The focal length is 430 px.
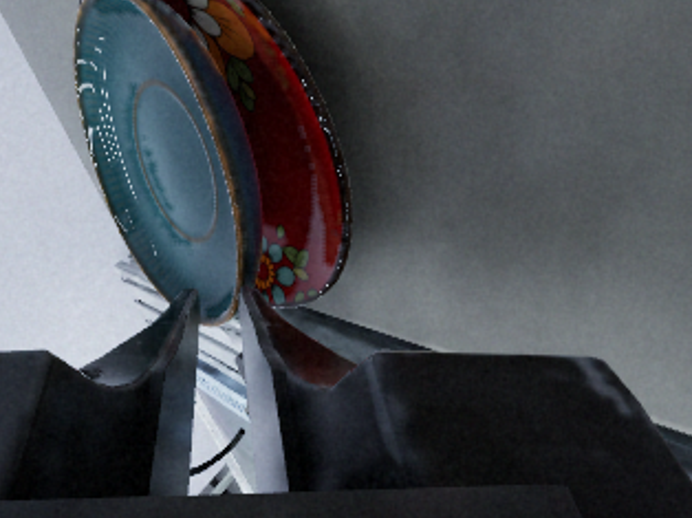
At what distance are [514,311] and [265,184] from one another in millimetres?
98

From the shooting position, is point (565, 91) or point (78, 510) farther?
point (565, 91)

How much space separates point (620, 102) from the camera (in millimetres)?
109

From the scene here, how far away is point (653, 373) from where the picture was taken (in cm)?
14.7

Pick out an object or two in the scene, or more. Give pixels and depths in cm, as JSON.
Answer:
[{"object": "teal plate", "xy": [184, 201], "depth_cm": 17.7}]

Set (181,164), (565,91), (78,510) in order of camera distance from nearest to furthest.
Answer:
(78,510)
(565,91)
(181,164)

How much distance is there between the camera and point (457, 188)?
14.1 centimetres

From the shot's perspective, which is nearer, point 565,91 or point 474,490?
point 474,490

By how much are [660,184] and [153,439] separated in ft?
0.385

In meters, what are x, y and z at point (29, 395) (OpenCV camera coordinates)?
(-0.024, 0.010, 0.028)

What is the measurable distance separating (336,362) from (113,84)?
0.575 feet

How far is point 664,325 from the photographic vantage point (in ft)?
0.447

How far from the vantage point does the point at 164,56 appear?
14.1 cm

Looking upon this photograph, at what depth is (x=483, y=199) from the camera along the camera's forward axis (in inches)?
5.48

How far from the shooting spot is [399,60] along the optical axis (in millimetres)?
125

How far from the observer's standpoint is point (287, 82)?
13.2 cm

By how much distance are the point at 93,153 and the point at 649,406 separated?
0.797 ft

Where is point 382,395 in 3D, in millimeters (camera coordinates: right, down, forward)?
(1, 10, 36)
